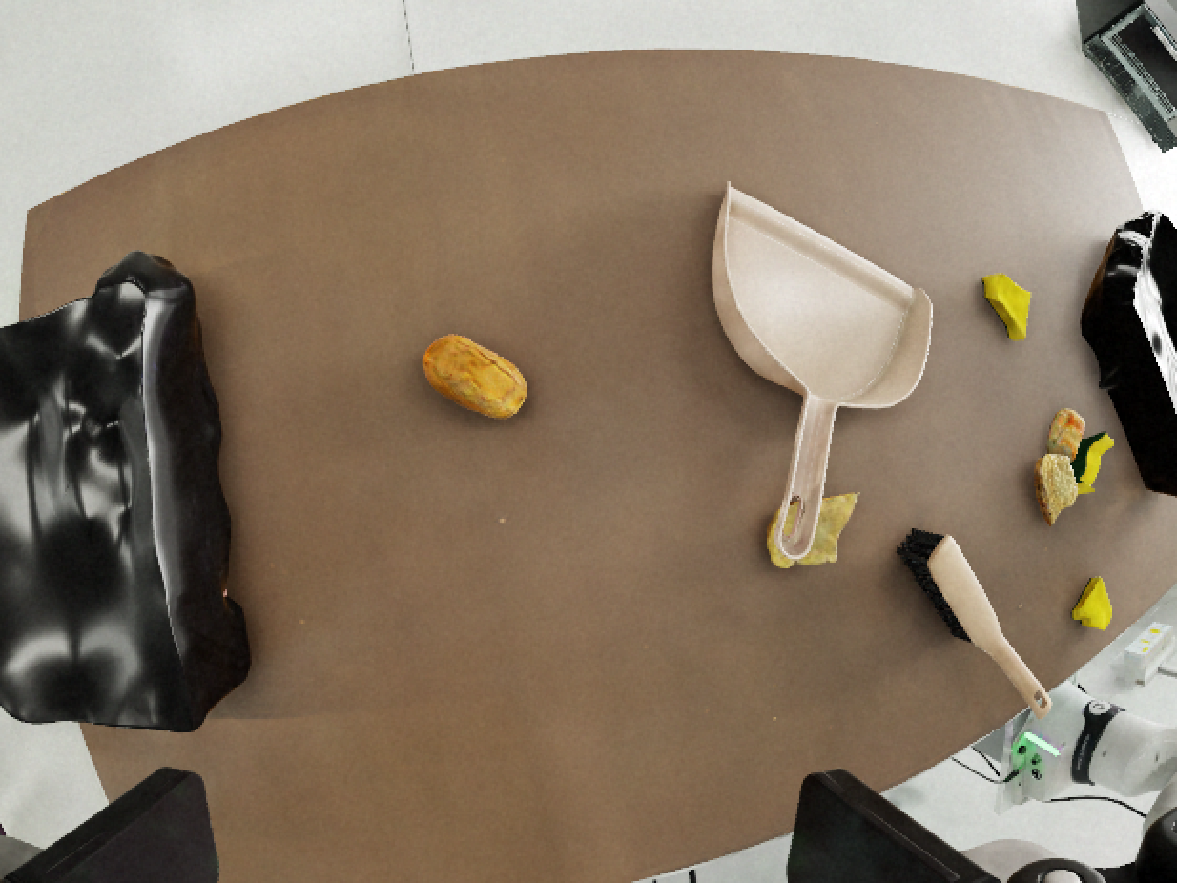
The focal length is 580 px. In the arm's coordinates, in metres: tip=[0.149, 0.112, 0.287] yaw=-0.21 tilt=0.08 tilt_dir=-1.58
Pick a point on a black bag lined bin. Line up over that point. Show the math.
Black bag lined bin: at (81, 498)
Where the gripper would land: (500, 532)
Offset right in the picture ≈ -0.328 m
Offset up in the picture ≈ 0.019 m
Picture right, in the arm's axes = (cos(yaw), sin(yaw)) = (cos(-0.21), sin(-0.21)) = (0.978, -0.208)
Picture up, in the arm's axes = (-sin(yaw), cos(yaw)) = (0.208, 0.978)
Move = offset right × picture right + offset up × picture up = -0.328 × (0.978, -0.208) + 0.019 × (0.208, 0.978) = (-0.317, 0.087) m
Target = tip + move = (0.149, 0.112) + (-0.317, 0.087) = (-0.168, 0.199) m
Length of the move = √((-0.317)² + 0.087²) = 0.329 m
Lined up to begin with (within 0.02 m)? 0.329 ≥ 0.02, so no
